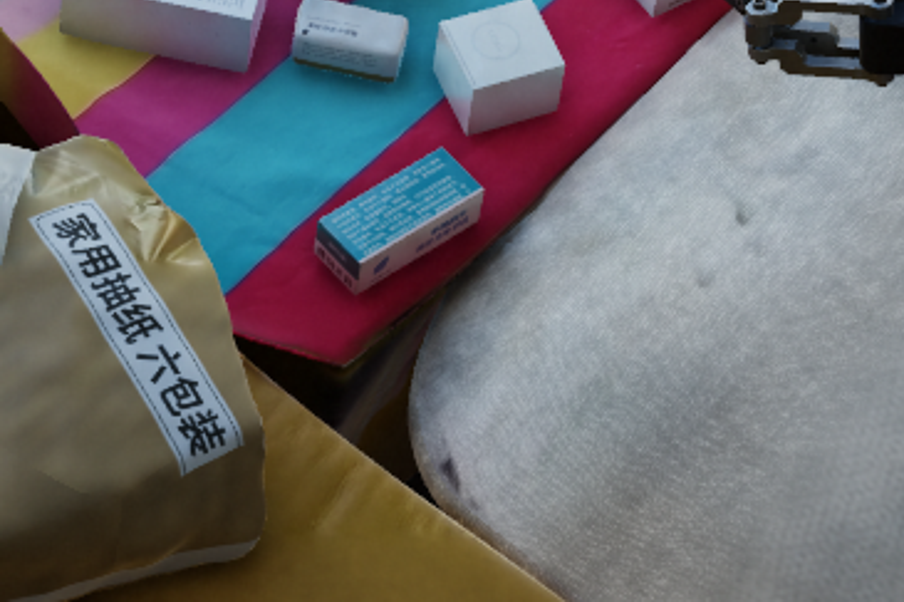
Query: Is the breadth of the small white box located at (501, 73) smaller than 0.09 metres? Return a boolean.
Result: True
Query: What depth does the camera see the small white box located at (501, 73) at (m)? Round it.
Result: ~2.4 metres.
